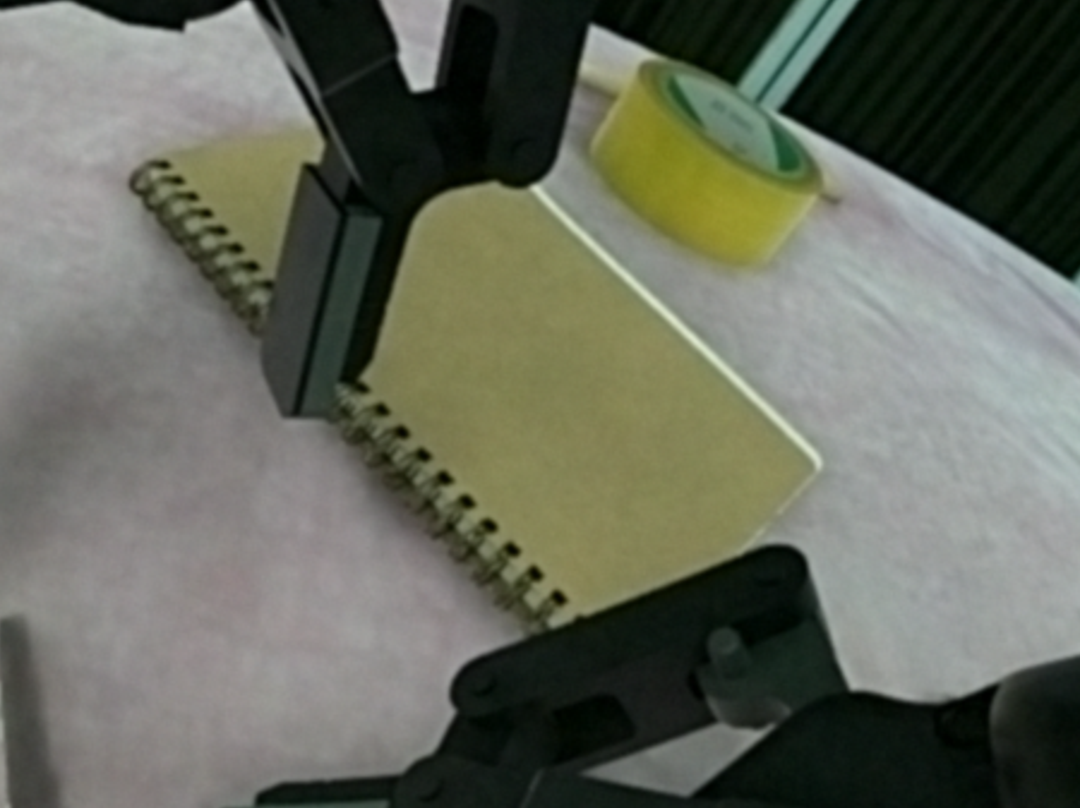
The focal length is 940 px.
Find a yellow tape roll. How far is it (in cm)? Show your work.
Pixel: (651, 159)
Edges: (614, 105), (793, 224)
Size in the image = √((793 − 614)² + (224 − 105)²) = 215 px
True size ≈ 9.9 cm
Depth = focal length × true size / size in the image = 940 × 9.9 / 215 = 43.3 cm
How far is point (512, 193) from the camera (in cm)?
34.8
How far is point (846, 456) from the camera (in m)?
0.362
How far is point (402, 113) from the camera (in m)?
0.123
